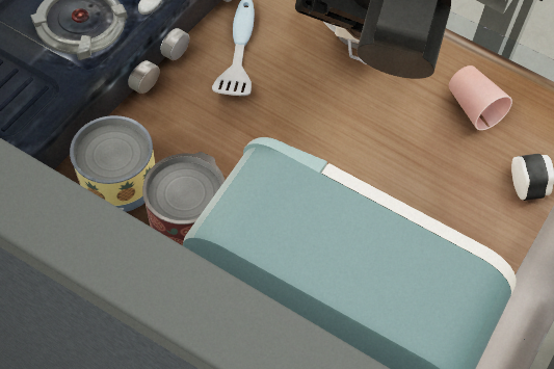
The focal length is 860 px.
Measured end to end, the pink cup @ column 474, row 84 is approximately 64 mm.
For the pink cup @ column 474, row 84, the width is 37 mm.
The camera sees the pink cup @ column 474, row 84 at a depth of 809 mm.
